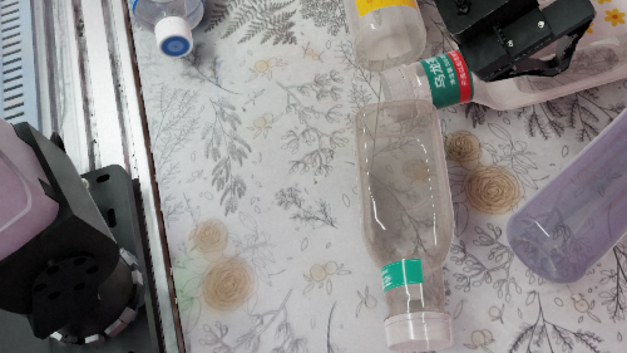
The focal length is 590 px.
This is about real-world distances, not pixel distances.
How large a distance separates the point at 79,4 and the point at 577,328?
533mm

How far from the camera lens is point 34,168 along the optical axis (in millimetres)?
276

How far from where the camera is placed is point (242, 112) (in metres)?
0.49

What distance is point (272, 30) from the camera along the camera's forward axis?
532 millimetres

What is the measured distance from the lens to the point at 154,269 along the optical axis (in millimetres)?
437

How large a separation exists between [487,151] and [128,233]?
0.894 feet

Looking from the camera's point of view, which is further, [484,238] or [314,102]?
[314,102]

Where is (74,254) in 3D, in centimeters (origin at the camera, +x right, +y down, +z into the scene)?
(-12.0, 3.9, 29.2)

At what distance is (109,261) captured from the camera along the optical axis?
318 mm

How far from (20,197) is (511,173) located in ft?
1.08

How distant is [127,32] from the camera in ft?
1.82

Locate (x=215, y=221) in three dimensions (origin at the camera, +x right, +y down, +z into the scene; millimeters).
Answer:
(-76, 35, 451)

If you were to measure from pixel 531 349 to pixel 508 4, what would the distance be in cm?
21.4

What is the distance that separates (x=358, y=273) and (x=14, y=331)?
24.5 cm

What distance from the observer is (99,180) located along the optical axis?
45.3cm

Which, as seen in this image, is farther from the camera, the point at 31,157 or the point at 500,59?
the point at 500,59

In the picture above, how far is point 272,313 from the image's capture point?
412 millimetres

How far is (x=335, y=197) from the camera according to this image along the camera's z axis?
44.7 centimetres

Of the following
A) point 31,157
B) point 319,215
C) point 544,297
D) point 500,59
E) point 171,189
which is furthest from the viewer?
point 171,189

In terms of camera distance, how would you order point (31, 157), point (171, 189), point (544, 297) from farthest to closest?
point (171, 189) > point (544, 297) > point (31, 157)

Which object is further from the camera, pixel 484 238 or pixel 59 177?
pixel 484 238

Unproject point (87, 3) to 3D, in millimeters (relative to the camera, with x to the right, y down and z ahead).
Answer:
(-224, -171, 579)

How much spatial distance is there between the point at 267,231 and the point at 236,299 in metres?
0.06
